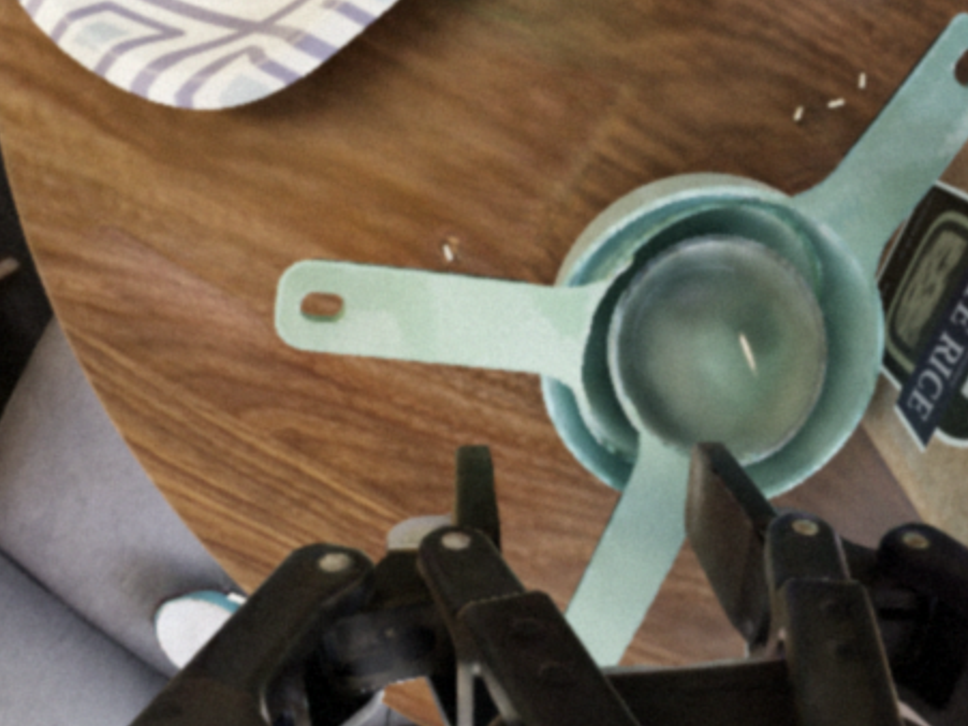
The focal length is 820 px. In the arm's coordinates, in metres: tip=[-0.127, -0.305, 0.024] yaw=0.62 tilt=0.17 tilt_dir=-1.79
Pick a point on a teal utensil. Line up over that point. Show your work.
Teal utensil: at (685, 340)
Spot straight below the gripper: (583, 393)
Offset right in the image ≈ 0.033 m
Offset up in the image ≈ 0.000 m
Image right, in the arm's axes = (cos(yaw), sin(yaw)) = (cos(0.62), sin(0.62)) = (0.814, 0.581)
Image up, in the arm's axes = (-sin(yaw), cos(yaw)) = (-0.581, 0.814)
Move = offset right × image right + offset up × image up = 0.033 × (0.814, 0.581) + 0.000 × (-0.581, 0.814) = (0.027, 0.019) m
New position = tip + move = (-0.127, -0.305) + (0.027, 0.019) = (-0.100, -0.286) m
Length of the move = √(0.027² + 0.019²) = 0.033 m
Already lined up (within 0.02 m)? 0.033 ≥ 0.02, so no
